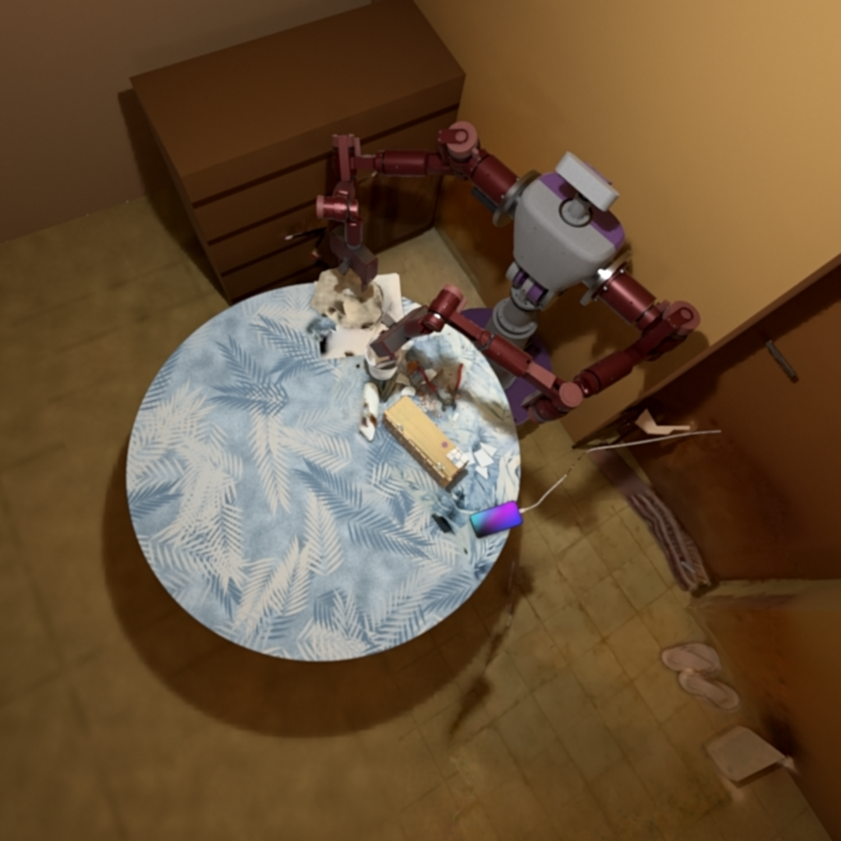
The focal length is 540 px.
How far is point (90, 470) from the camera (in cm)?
226.5
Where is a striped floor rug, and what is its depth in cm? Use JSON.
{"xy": [688, 561], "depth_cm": 241.8}
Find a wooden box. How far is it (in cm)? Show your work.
Location: (438, 457)
Edges: (390, 407), (456, 474)
Apparent size = sqrt((456 - 390)**2 + (474 - 407)**2) = 94 px
Physical size ~ 27.9 cm
Distance from the camera = focal length * physical size / apparent size = 540 * 27.9 / 94 = 160.3 cm
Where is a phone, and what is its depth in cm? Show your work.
Location: (479, 521)
Edges: (472, 527), (519, 511)
Apparent size = sqrt((519 - 472)**2 + (527 - 511)**2) = 50 px
Physical size ~ 15.6 cm
Distance from the camera = focal length * physical size / apparent size = 540 * 15.6 / 50 = 168.5 cm
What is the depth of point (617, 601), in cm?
234.6
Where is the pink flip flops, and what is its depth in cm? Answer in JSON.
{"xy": [700, 656], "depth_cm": 230.1}
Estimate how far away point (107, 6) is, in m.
1.933
